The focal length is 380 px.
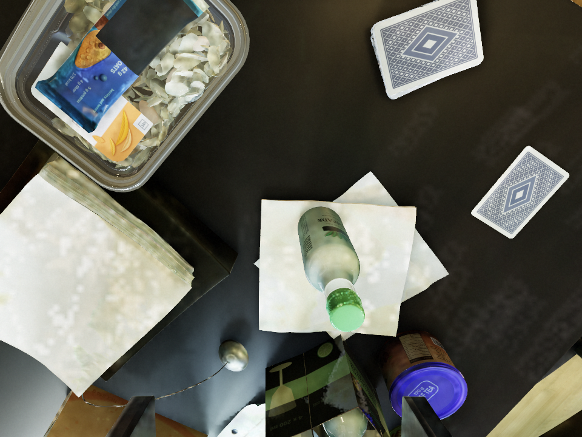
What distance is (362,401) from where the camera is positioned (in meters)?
0.41

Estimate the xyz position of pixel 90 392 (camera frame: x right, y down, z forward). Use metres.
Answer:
(-0.263, 0.227, 0.488)

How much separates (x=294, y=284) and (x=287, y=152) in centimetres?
15.3

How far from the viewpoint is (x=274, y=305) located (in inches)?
17.90

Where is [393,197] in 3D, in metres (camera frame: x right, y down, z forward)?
(0.110, -0.023, 0.421)

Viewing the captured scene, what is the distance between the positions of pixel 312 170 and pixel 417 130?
4.45 inches

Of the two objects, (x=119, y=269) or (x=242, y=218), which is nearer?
(x=119, y=269)

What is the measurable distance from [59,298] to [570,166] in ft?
1.75

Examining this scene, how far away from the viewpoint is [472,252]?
0.45 metres

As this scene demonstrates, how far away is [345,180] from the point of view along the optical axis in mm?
411

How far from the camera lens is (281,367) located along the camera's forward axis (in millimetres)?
490

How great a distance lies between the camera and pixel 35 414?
0.52 meters

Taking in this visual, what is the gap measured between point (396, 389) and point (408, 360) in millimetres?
36

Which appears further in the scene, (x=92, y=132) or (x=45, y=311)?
(x=45, y=311)

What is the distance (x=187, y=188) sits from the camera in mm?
404

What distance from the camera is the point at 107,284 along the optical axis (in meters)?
0.35

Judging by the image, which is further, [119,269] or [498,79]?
[498,79]

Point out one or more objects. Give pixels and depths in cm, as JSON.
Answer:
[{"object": "snack bar", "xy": [94, 56], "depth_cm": 27.8}, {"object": "clear plastic container", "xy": [25, 17], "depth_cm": 27.8}, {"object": "single card", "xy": [545, 176], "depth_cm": 42.0}]
